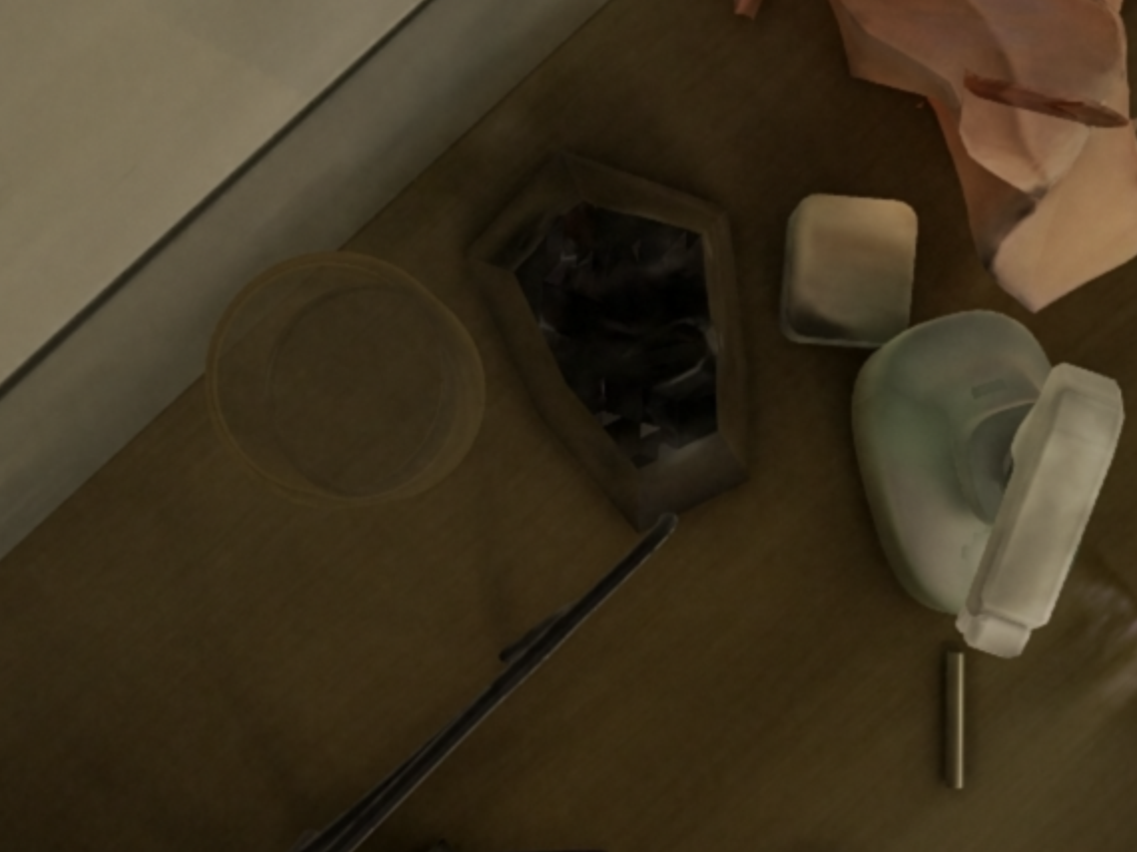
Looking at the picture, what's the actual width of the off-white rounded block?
5.2 cm
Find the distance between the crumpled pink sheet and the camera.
81.1 cm
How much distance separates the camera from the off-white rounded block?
86.6 cm
